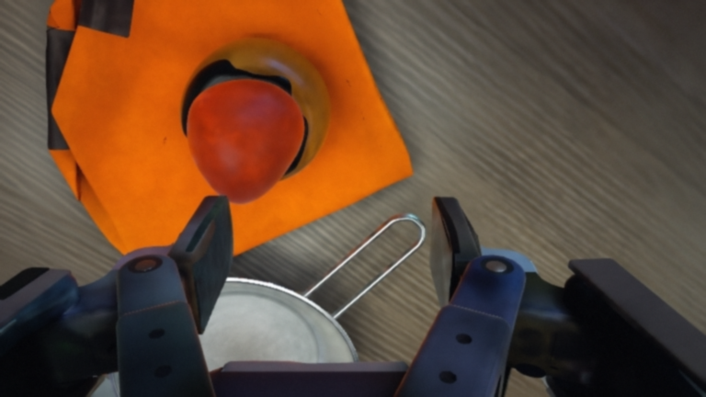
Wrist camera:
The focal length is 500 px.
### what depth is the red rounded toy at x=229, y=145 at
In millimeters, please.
about 165 millimeters

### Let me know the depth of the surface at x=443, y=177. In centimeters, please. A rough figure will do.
about 25 centimeters

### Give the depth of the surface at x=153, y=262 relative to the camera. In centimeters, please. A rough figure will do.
about 11 centimeters

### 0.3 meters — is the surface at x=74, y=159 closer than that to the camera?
yes

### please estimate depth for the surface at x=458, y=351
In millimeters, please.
about 76 millimeters

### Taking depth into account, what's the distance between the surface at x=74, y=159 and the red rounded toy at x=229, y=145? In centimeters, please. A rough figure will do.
about 10 centimeters

